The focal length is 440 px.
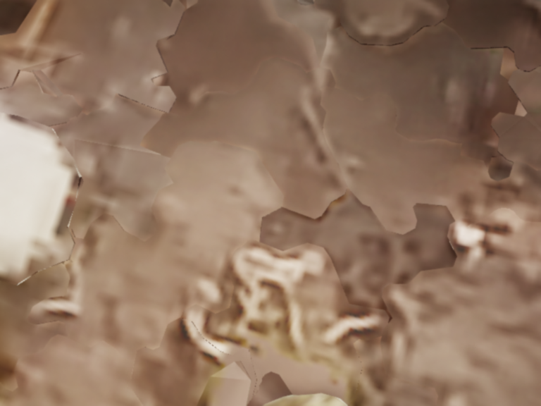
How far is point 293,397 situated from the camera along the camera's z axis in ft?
0.262

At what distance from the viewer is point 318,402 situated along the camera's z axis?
0.247ft

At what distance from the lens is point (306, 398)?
3.06 inches

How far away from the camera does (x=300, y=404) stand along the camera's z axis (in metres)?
0.076

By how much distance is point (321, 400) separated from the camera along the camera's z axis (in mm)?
76

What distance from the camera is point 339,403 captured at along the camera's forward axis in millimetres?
73

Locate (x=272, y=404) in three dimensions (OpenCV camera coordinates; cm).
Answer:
(0.0, 3.6, 7.9)

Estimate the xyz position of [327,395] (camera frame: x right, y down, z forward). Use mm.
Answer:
(10, 34, 77)

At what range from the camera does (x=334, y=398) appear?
0.075 meters

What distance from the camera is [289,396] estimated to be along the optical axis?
0.081m

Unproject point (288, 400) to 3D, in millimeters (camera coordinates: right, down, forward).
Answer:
(3, 36, 79)

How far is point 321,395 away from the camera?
7.7 cm
